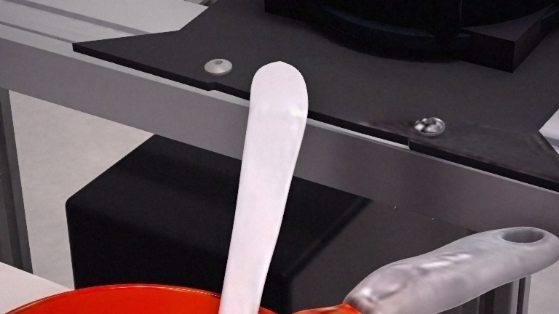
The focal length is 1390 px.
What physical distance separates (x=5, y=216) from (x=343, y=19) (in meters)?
0.295

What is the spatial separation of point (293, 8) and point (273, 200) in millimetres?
103

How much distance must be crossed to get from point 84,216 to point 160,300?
34.7 cm

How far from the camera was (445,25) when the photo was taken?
0.406m

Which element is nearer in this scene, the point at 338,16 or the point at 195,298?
the point at 195,298

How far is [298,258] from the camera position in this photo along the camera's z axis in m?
0.637

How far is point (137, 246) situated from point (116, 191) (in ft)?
0.114

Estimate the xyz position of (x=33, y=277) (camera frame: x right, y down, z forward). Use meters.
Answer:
(-0.070, 0.034, 0.395)

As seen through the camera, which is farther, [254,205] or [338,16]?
[338,16]

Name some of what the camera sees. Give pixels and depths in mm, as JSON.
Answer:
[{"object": "white spoon", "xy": [256, 192], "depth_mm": 358}]

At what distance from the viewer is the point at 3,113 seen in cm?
64.3

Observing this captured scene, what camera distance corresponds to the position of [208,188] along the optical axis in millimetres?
689

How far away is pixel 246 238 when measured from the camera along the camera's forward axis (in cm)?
34.6

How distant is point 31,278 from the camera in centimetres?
39.4

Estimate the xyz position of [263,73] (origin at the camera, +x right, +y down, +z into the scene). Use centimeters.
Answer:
(-0.4, -2.4, 39.5)

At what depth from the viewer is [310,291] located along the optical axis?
65.0 cm

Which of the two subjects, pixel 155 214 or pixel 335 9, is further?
pixel 155 214

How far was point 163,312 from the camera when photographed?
0.339 metres
